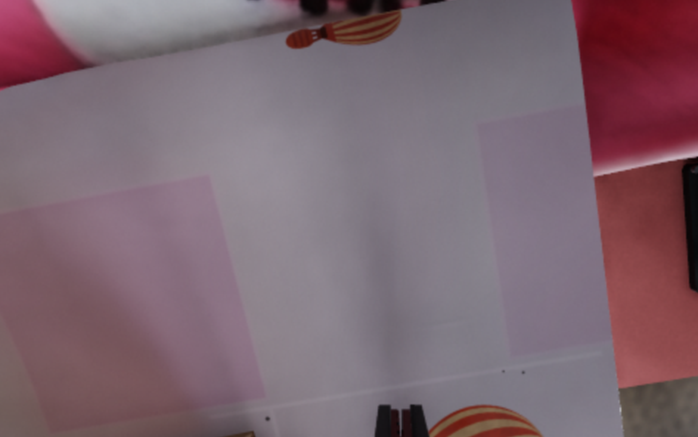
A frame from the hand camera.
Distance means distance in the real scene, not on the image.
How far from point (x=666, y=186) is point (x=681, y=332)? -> Approximately 22.7 cm
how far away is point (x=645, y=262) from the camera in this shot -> Approximately 50.7 cm
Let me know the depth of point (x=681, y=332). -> Approximately 52.1 cm
